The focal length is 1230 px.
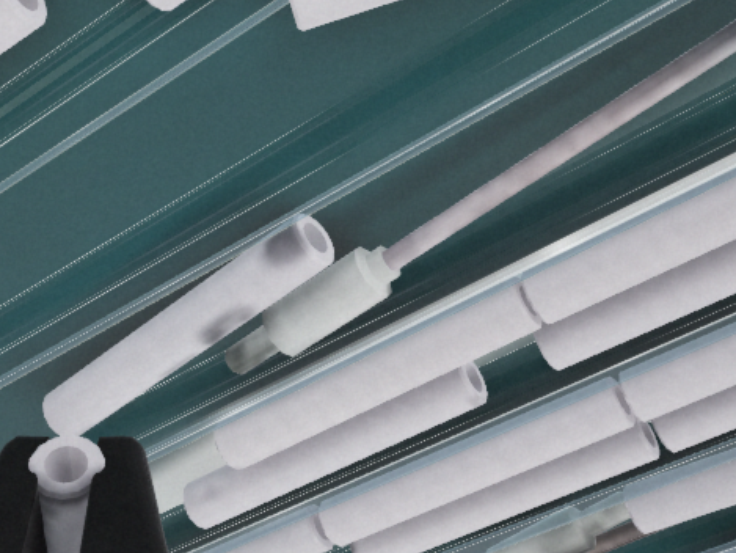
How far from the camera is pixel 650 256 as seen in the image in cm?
11.8

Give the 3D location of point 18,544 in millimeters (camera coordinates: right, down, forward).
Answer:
(-24, 18, 82)

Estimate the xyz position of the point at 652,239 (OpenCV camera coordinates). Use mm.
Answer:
(26, -4, 118)

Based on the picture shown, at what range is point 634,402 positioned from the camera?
0.13m

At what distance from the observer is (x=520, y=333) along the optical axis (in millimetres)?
125

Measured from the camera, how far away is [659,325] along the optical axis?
126 mm

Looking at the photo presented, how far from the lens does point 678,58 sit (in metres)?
0.11

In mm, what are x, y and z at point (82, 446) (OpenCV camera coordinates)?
(-22, 13, 92)

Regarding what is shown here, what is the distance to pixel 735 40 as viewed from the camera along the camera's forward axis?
0.11 metres

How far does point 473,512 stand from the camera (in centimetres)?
14.7

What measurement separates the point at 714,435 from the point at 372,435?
36mm

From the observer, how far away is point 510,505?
14.5 centimetres

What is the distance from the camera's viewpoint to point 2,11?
0.09 meters
